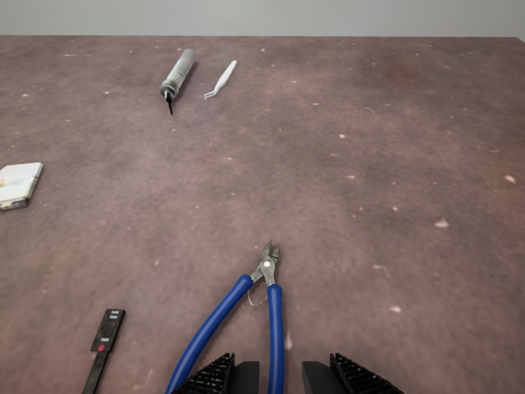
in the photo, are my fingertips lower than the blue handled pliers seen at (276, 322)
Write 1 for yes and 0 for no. 1.
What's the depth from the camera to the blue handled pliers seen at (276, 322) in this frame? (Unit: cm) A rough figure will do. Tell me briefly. I'd say 17 cm.
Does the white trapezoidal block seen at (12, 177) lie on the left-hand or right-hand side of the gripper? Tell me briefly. Hmm, left.
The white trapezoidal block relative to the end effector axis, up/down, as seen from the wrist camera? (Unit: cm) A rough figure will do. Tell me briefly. Shift 12 cm up to line up.
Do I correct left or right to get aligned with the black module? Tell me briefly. I'm going with left.
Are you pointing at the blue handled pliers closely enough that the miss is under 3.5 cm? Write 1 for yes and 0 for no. 1
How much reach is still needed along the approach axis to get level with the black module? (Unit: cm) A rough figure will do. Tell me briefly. Around 3 cm forward.
